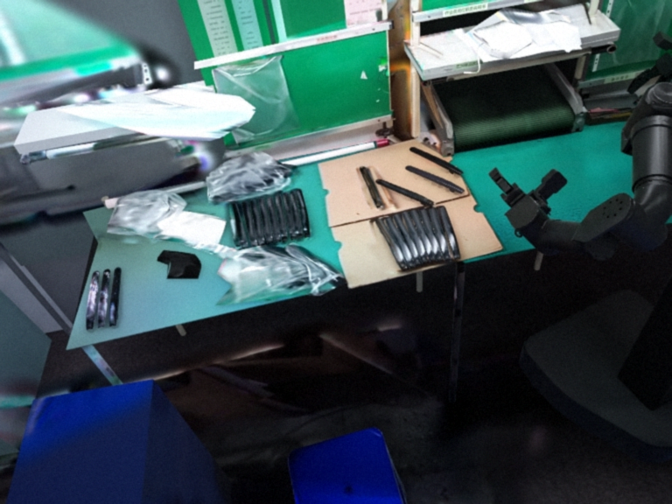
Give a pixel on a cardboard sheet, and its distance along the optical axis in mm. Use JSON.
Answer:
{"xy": [349, 186], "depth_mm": 1881}

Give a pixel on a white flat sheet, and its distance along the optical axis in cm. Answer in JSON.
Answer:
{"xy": [180, 118], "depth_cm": 161.2}

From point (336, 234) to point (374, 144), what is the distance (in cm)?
47.5

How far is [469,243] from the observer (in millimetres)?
1644

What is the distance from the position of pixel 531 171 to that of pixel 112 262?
1426mm

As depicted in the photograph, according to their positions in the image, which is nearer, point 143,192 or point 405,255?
point 405,255

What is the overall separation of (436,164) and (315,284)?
0.660 m

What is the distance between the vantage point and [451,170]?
6.082ft

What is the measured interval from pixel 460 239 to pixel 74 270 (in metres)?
1.770

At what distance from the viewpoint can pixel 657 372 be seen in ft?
5.869

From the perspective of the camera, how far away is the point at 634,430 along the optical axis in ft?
6.125

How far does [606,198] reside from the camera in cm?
170.8

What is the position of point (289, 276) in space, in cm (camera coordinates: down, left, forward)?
(7.2, 13.9, 161.2)

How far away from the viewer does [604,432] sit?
195.4 centimetres

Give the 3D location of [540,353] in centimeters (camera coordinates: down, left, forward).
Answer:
(39.2, -79.3, 210.4)

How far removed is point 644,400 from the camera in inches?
75.18

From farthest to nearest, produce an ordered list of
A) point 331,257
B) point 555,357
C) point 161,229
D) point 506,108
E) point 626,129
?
point 555,357, point 506,108, point 161,229, point 331,257, point 626,129

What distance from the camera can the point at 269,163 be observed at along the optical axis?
1961 millimetres

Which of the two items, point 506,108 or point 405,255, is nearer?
point 405,255
